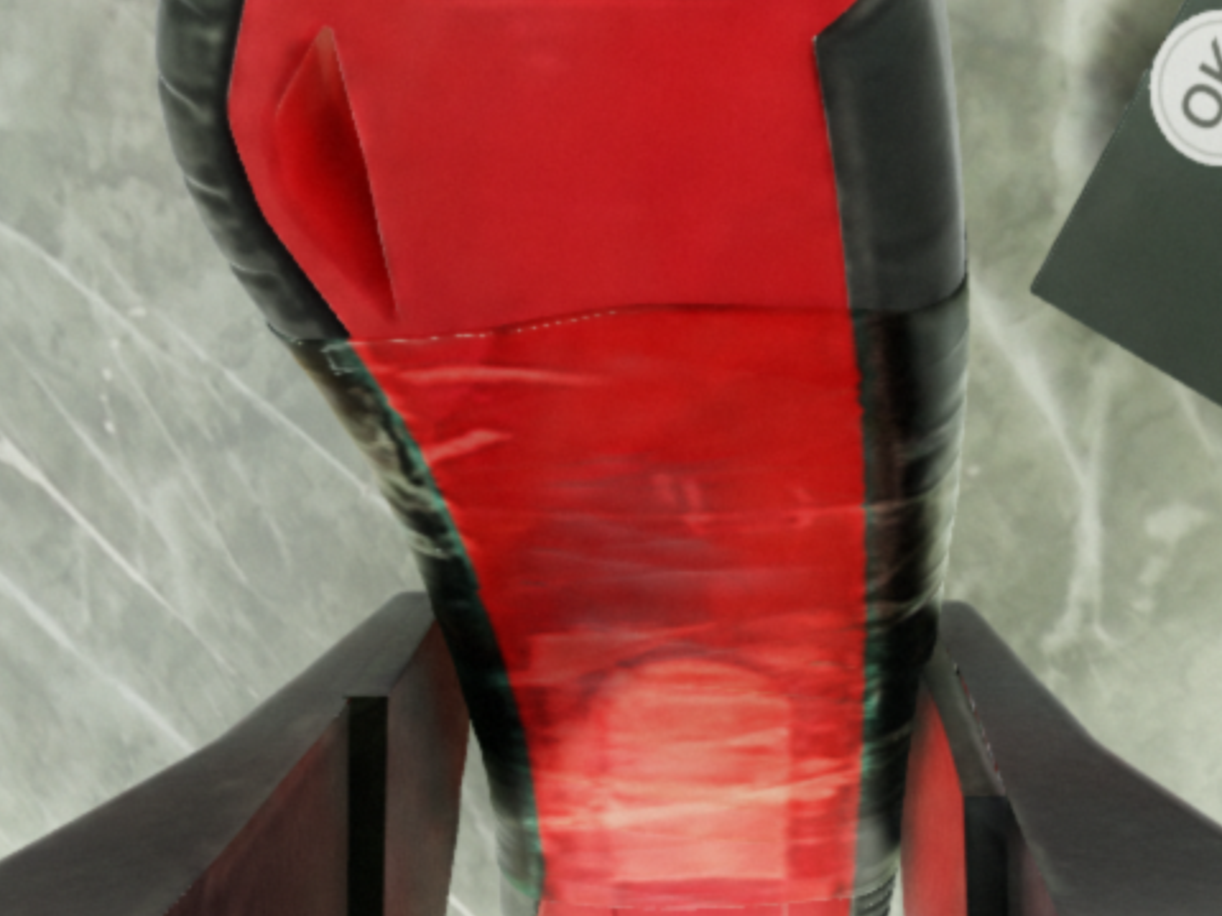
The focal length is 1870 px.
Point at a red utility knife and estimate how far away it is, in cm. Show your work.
Position in the image: (687, 534)
Opposite edges: (273, 332), (968, 282)
Size in the image = sqrt((968 - 273)^2 + (332 - 282)^2) = 697 px
Real size: about 3.8 cm
Depth = focal length * real size / size in the image = 1870 * 3.8 / 697 = 10.2 cm
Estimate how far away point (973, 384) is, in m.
0.271
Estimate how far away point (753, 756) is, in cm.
13.0
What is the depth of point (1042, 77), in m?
0.243
